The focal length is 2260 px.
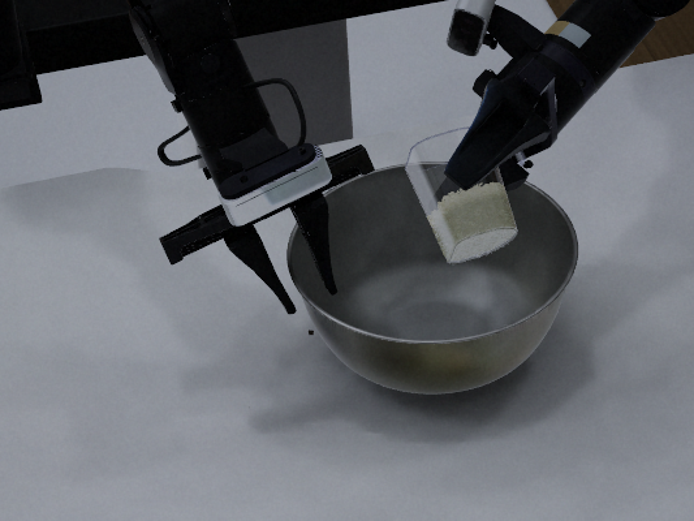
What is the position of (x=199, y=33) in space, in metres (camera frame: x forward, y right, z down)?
(1.589, -0.104, -0.160)

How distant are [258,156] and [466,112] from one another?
115.2 centimetres

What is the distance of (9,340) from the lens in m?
1.769

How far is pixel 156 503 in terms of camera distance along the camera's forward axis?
1.620m

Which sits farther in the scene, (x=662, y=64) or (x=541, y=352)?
(x=662, y=64)

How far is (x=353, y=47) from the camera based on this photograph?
9.279 ft

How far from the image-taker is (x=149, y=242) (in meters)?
1.857

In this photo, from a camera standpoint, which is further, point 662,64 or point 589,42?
point 662,64

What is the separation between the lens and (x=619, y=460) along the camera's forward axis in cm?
163.1

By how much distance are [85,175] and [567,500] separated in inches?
22.11

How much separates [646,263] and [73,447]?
0.481 meters

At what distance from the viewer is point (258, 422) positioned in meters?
1.681

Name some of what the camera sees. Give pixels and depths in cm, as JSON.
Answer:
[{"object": "clear container", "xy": [460, 219], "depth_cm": 156.5}]

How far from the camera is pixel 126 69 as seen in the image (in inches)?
110.83

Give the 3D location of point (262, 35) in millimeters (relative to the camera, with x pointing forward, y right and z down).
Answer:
(2299, -86, -229)

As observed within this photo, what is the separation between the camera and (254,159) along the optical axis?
157.6cm

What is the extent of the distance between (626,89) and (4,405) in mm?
638

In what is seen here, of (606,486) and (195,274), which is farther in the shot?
(195,274)
